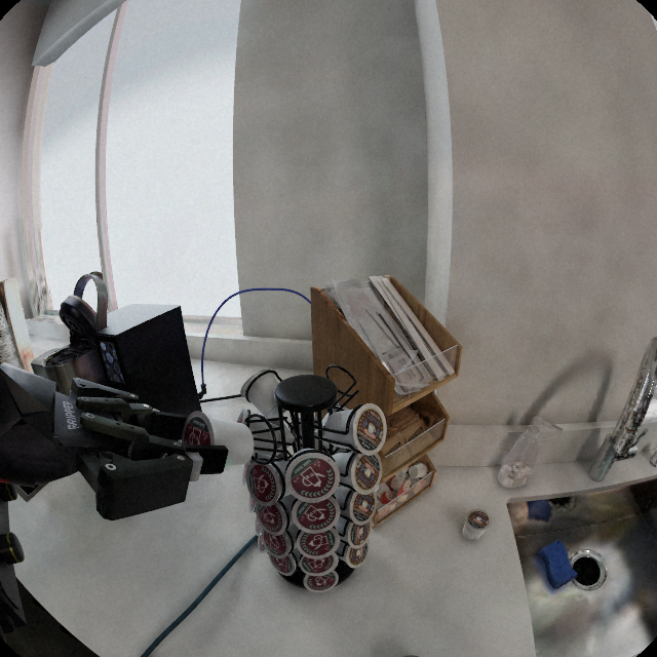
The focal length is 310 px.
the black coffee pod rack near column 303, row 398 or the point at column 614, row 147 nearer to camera The black coffee pod rack near column 303, row 398
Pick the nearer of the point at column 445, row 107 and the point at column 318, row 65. The point at column 445, row 107
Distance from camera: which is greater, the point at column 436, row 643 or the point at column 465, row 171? The point at column 465, row 171
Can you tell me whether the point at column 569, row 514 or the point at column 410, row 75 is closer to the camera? The point at column 569, row 514
